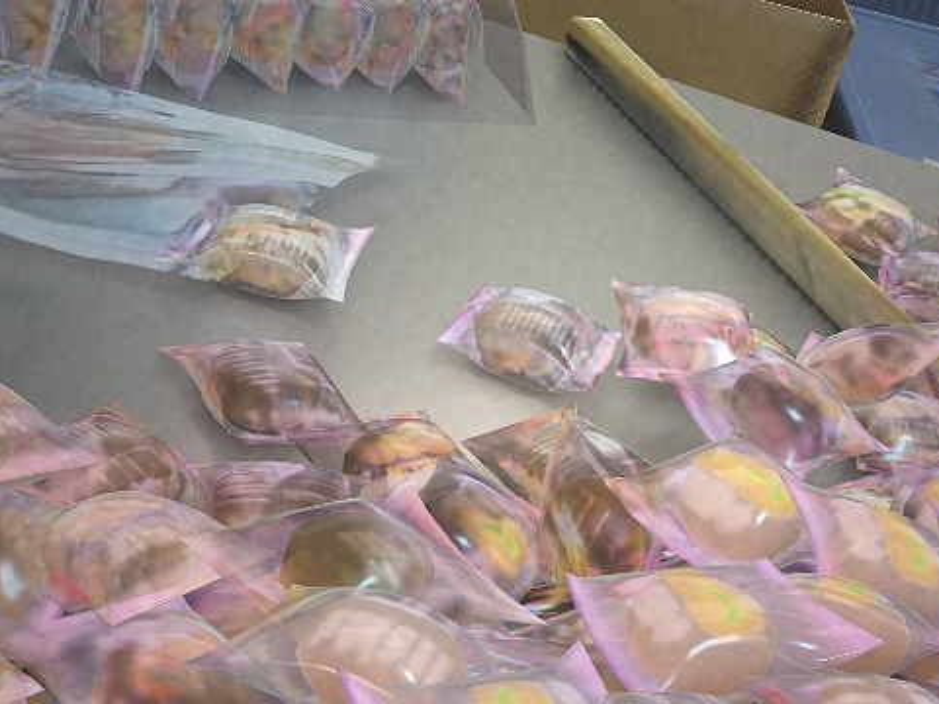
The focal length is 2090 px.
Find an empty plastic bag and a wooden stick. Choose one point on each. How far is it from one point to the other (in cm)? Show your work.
Empty plastic bag: at (147, 165), depth ≈ 110.0 cm
Wooden stick: at (777, 216), depth ≈ 125.3 cm
Gap in the image plane ≈ 34.3 cm
Depth gap = 125.3 − 110.0 = 15.3 cm
Straight-line distance = √(gap in the image plane² + depth gap²) = √(34.3² + 15.3²) = 37.6 cm
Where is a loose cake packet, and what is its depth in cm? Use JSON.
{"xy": [249, 235], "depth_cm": 104.1}
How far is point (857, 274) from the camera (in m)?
1.212
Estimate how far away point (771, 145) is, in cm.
141.5
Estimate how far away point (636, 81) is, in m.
1.379
